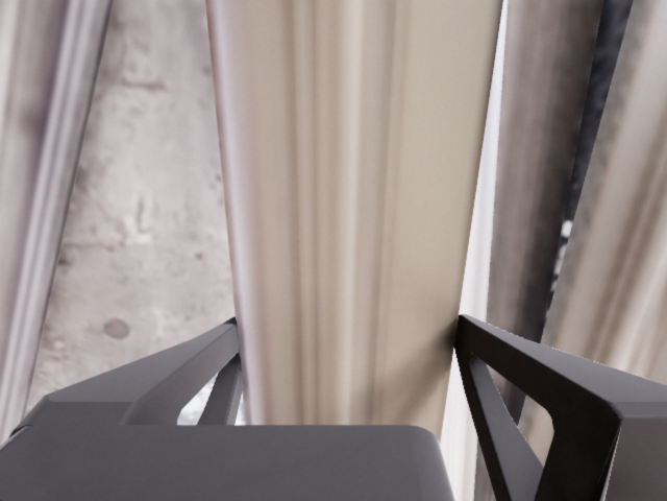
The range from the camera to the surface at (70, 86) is 16.9 cm.
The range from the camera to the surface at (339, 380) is 13.9 cm.
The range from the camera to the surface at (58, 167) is 18.1 cm.
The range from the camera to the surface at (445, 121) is 11.5 cm.
